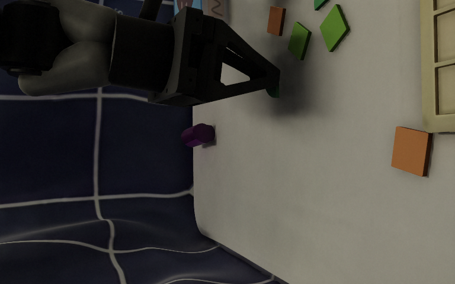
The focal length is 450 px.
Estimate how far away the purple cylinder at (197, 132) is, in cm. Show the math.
Real span: about 2.6 cm
Opposite edges: (195, 125), (201, 144)
Span in the image = sqrt((201 - 195)^2 + (144 - 125)^2) = 20 px
Depth = focal length * real span / span in the image = 450 * 2.6 / 20 = 58.5 cm
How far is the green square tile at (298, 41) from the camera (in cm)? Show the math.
Real span: about 2.6 cm
Opposite edges: (295, 56), (303, 26)
Span in the image = sqrt((303 - 295)^2 + (56 - 26)^2) = 31 px
Depth = focal length * real span / span in the image = 450 * 2.6 / 31 = 37.7 cm
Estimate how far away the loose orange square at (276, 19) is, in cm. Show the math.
Real span: about 2.5 cm
Opposite edges: (274, 34), (278, 7)
Span in the image = sqrt((278 - 274)^2 + (34 - 7)^2) = 27 px
Depth = focal length * real span / span in the image = 450 * 2.5 / 27 = 41.7 cm
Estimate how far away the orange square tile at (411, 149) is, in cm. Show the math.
Real span: about 2.6 cm
Opposite edges: (408, 172), (414, 129)
Span in the image = sqrt((414 - 408)^2 + (172 - 129)^2) = 43 px
Depth = focal length * real span / span in the image = 450 * 2.6 / 43 = 27.2 cm
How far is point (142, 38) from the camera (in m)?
0.342
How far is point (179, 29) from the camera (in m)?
0.342
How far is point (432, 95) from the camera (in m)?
0.254
